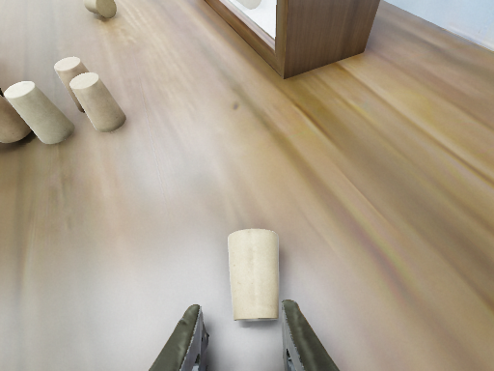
Check the distance from my fingertips to the pale cork seen at [47, 112]. Give it in millimeters. Digits only.
156
Which way is point [163, 199], left or right of the gripper jaws?
left
Is the gripper going to be short of point [479, 54] even after moving 320 millimeters in the direction it points? True or false?
False.
How far in front of the end effector tip, along its axis, is point [163, 199] (millimeters)? Digits only.
54
To aim straight at point [480, 59], how far up or down in the gripper frame should the gripper travel (millimeters)? Digits only. Count down as positive.
-82
In the gripper frame, how far must I translate up or down so I'm aligned with point [163, 199] (millimeters)? Digits only. Positive means down.
-17
Tell me whether point [480, 59] sits left of the fingers. True or false?
False.
